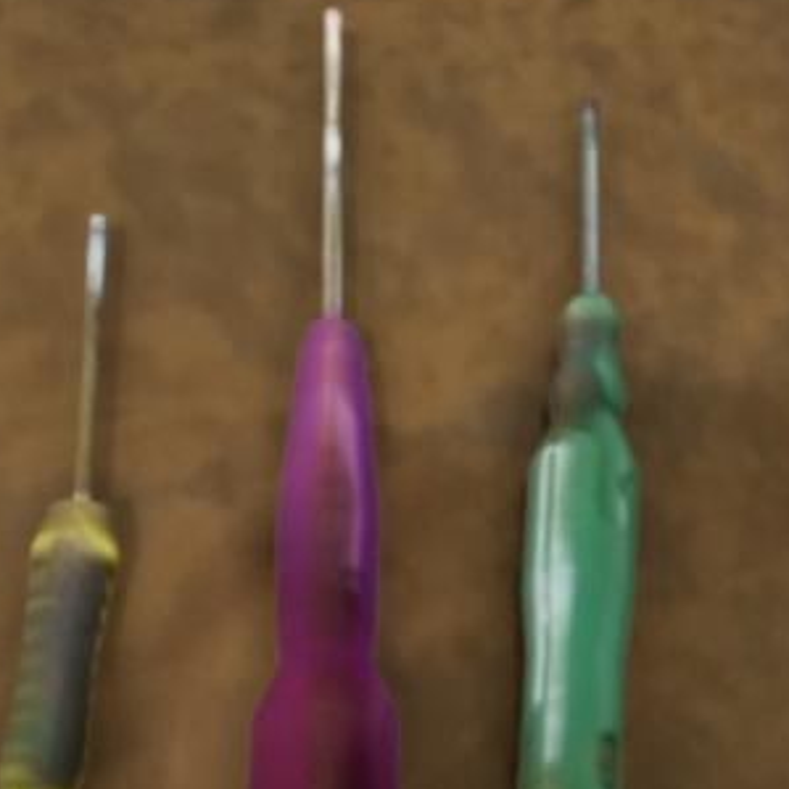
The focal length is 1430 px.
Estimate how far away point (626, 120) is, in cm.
25.5
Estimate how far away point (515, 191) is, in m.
0.242
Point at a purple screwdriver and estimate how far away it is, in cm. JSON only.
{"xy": [294, 787], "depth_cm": 17.2}
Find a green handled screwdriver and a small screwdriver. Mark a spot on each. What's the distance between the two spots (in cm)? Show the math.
Green handled screwdriver: pixel (560, 700), depth ≈ 19.0 cm
Small screwdriver: pixel (46, 703), depth ≈ 17.6 cm
Difference across the image ≈ 6.4 cm
Depth difference = 19.0 − 17.6 = 1.4 cm
Distance = √(difference across the image² + depth difference²) = √(6.4² + 1.4²) = 6.6 cm
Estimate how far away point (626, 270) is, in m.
0.241
